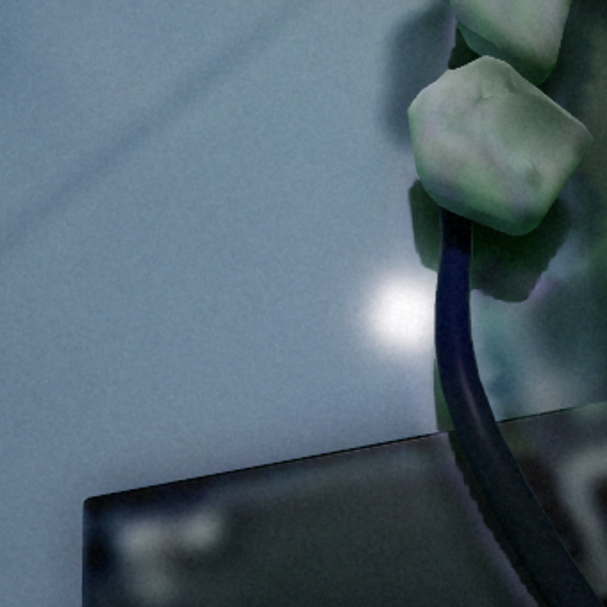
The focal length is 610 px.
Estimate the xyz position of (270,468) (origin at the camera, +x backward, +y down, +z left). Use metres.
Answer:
(-0.103, 0.027, 0.005)

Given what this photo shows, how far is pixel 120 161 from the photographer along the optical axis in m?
0.14

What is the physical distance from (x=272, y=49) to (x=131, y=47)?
1.45 inches

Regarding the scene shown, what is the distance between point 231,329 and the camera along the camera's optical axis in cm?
12.2

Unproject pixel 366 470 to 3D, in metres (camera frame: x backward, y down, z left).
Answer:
(-0.101, 0.027, -0.010)

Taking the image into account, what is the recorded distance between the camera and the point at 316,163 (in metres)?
0.13

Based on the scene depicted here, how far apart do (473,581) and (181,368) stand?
63 mm

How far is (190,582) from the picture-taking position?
99mm

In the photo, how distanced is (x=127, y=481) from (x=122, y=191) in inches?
2.43

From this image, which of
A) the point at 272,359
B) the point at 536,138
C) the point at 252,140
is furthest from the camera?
the point at 252,140

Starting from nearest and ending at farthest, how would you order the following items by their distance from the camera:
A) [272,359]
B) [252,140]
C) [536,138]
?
[536,138] < [272,359] < [252,140]

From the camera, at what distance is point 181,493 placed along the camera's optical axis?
10.4 centimetres

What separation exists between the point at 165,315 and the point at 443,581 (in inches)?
2.75

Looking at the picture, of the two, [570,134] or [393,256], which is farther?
[393,256]

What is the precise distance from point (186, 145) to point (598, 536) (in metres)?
0.11

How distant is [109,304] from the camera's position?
0.419ft

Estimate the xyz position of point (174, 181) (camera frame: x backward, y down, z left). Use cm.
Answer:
(-13.7, -2.7, 2.9)

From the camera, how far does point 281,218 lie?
0.13m

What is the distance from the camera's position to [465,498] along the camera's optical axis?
97 mm

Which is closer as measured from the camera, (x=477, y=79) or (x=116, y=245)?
(x=477, y=79)

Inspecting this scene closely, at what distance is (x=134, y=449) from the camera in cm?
11.6

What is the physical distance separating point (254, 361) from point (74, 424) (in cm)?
3.5

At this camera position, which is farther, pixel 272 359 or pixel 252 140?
pixel 252 140
